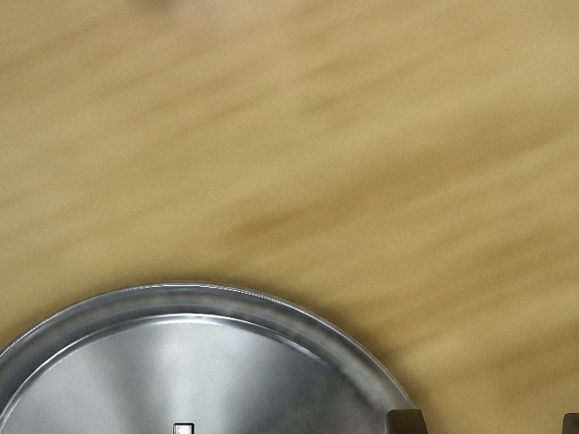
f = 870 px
In this image, the depth of the surface at (464, 201) is roughly 19 cm.
From where the picture was taken, the surface at (309, 80) is about 19 cm away.
The camera's distance to the surface at (259, 267) comes out to 20 cm.
Along the camera's viewing axis, the surface at (365, 107) is 19 cm out.
